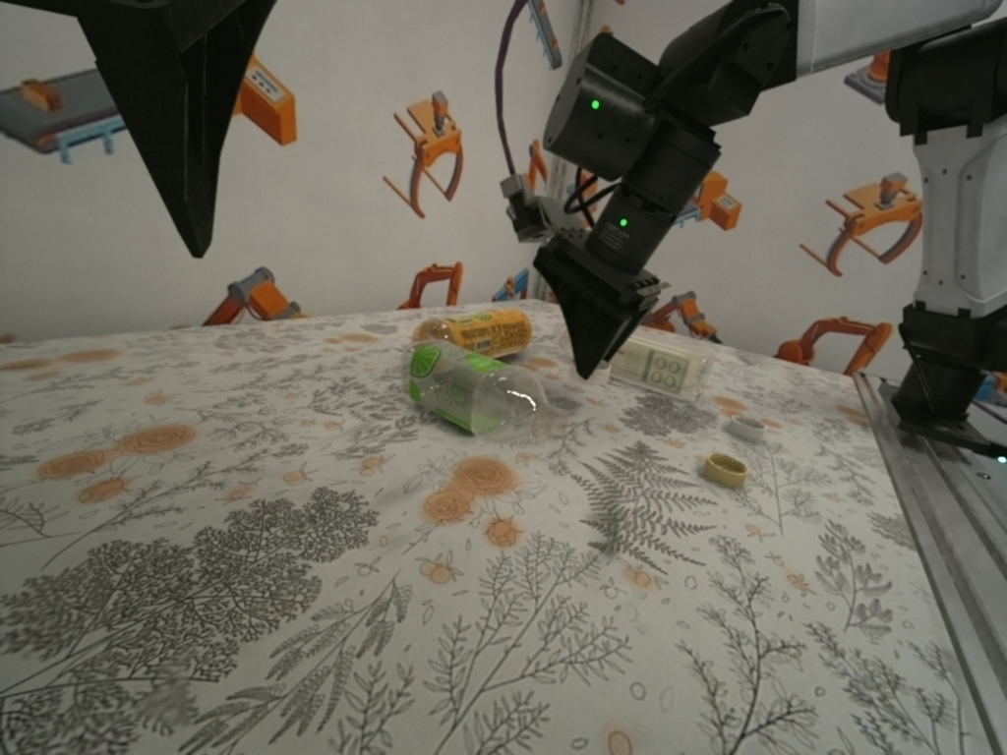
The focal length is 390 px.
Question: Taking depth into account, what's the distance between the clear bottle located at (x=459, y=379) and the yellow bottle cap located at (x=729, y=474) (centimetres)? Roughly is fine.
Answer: 22 cm.

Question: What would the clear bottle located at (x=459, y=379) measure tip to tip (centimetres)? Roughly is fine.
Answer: 16 cm.

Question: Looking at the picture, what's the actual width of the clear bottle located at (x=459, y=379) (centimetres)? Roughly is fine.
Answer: 6 cm.

